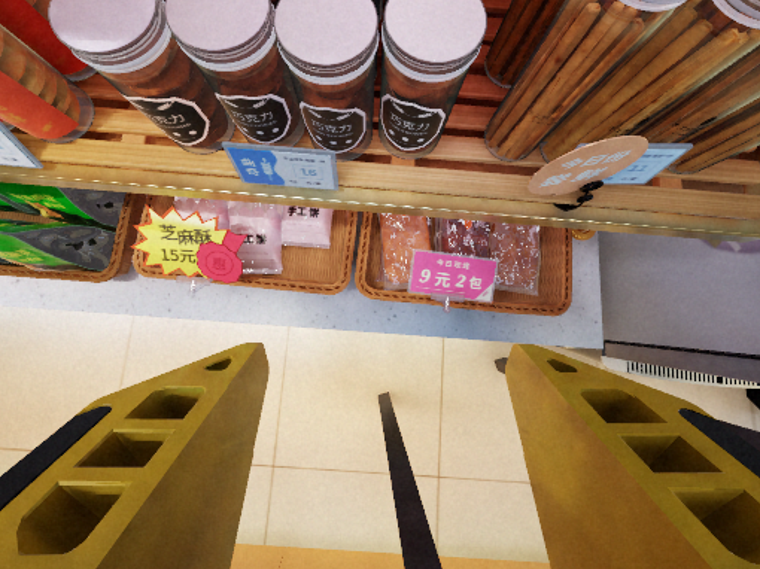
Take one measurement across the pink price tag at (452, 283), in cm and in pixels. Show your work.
True span ≈ 14.5 cm
Endpoints: (410, 277), (494, 289)
Span in the image = √((494 − 410)² + (289 − 277)²) = 85 px
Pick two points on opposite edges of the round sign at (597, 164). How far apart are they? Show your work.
True span ≈ 9.6 cm
Endpoints: (547, 194), (643, 137)
Span in the image = √((643 − 547)² + (194 − 137)²) = 112 px
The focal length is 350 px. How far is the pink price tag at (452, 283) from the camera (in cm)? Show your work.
Distance from the camera = focal length × true span / span in the image = 350 × 14.5 / 85 = 59.7 cm
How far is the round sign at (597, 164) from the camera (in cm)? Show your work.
Distance from the camera = focal length × true span / span in the image = 350 × 9.6 / 112 = 30.0 cm
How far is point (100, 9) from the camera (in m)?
0.218
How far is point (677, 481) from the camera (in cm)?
5.3
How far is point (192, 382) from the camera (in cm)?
7.7
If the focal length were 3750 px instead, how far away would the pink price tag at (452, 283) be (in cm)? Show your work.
Distance from the camera = focal length × true span / span in the image = 3750 × 14.5 / 85 = 639.7 cm
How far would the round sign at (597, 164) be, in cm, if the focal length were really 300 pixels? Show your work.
Distance from the camera = focal length × true span / span in the image = 300 × 9.6 / 112 = 25.7 cm
